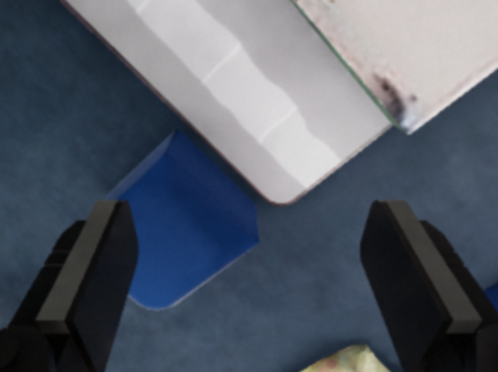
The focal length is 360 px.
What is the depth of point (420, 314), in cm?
7.0
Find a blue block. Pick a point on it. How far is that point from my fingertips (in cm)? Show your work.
Where the fingertips would meet: at (250, 227), depth ~ 9.8 cm
Blue block: at (202, 236), depth ~ 15.3 cm
Ahead = object depth - fingertip depth = 15.3 - 9.8 = 5.5 cm
Right of the fingertips ~ -1.8 cm
Down from the fingertips ~ 0.9 cm
Straight-line distance = sqrt(ahead**2 + right**2 + down**2) = sqrt(5.5**2 + (-1.8)**2 + 0.9**2) = 5.9 cm
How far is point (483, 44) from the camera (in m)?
0.145
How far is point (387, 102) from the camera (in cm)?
15.6
